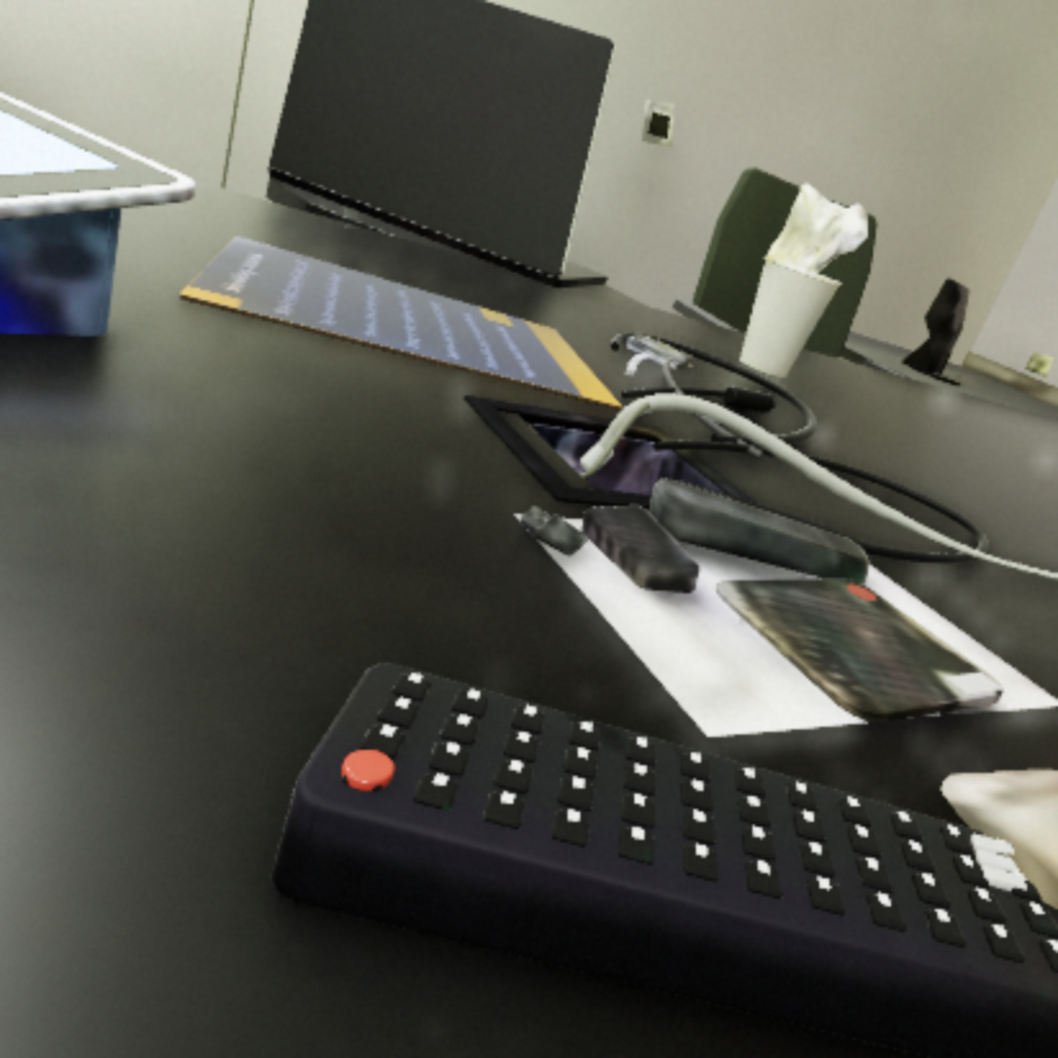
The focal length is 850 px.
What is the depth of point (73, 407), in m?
0.291
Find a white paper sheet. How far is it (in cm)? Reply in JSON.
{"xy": [702, 666], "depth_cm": 26.9}
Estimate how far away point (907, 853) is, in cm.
18.6
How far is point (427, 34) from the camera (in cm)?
100.1
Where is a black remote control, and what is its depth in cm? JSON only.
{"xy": [540, 815], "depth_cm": 16.1}
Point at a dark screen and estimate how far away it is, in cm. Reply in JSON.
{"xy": [394, 60], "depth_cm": 100.4}
